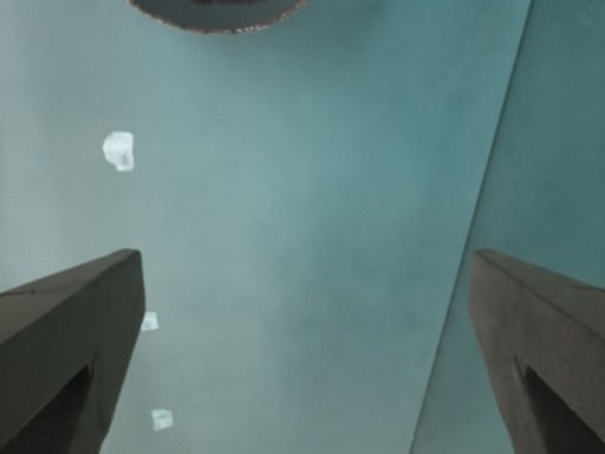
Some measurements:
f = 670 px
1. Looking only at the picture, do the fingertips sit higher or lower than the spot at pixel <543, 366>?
Higher.
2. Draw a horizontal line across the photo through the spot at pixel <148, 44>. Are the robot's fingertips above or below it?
Below.
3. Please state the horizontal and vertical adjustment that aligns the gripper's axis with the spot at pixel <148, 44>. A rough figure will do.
Left: 6 cm, up: 4 cm.
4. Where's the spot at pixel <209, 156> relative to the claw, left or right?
Left.
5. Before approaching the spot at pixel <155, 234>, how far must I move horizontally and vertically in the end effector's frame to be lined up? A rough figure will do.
Left: 7 cm, down: 5 cm.
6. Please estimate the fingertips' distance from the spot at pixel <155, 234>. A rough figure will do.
19 cm.
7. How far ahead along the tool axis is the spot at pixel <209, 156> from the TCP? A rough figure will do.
16 cm.
